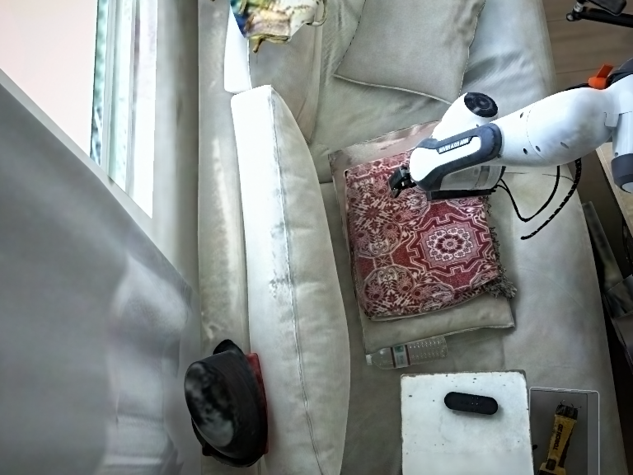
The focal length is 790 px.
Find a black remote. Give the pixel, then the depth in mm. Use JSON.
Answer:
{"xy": [476, 400], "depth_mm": 1681}

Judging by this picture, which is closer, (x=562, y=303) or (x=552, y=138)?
(x=552, y=138)

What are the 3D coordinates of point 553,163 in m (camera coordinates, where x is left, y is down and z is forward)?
(-0.379, -0.118, 1.270)

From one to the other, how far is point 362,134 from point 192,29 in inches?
21.45

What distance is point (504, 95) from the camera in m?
2.139

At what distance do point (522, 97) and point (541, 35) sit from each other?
196mm

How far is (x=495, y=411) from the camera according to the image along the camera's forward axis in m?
1.672

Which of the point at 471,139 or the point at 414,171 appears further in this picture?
the point at 414,171

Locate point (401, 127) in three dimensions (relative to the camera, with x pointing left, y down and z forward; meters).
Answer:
(-0.236, -0.304, 2.194)

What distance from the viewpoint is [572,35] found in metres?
2.616

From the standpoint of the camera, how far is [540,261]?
6.501 ft

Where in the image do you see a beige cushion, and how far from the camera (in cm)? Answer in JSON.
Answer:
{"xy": [433, 326], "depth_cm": 195.2}

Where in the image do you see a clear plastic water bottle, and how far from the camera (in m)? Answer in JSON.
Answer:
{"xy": [416, 350], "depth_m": 1.957}

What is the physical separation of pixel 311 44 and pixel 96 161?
73.7 centimetres

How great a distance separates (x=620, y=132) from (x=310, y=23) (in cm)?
91.3

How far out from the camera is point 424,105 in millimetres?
2196

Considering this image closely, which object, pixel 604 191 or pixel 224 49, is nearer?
pixel 224 49

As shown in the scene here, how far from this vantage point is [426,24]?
82.53 inches

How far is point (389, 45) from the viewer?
212.7 cm

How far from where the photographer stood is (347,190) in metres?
2.012
